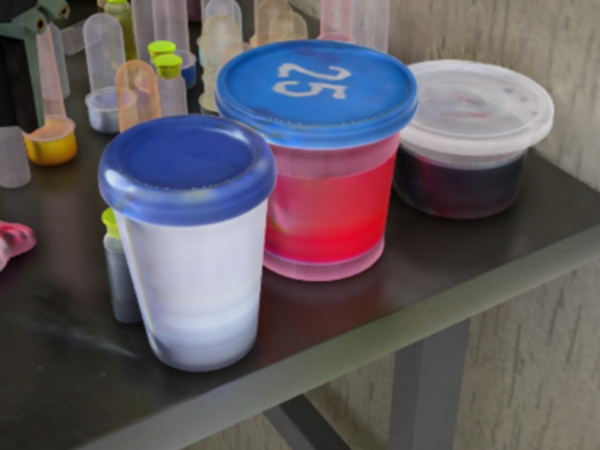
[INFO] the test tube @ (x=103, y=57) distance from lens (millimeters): 585
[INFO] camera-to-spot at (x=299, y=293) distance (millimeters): 479
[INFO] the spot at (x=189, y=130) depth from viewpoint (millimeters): 413
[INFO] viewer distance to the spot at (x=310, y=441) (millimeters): 899
